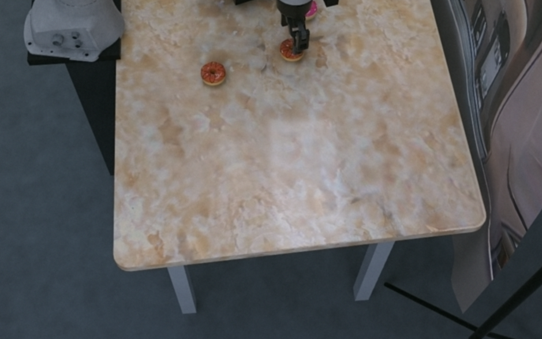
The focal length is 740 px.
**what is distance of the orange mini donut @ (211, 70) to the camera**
around 1.61m

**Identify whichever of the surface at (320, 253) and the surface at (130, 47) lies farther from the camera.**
the surface at (320, 253)

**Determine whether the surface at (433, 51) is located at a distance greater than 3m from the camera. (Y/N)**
N

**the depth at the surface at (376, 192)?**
around 1.51m

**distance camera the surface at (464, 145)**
around 1.56m

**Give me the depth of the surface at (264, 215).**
around 1.48m

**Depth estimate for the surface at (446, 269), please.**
around 2.21m

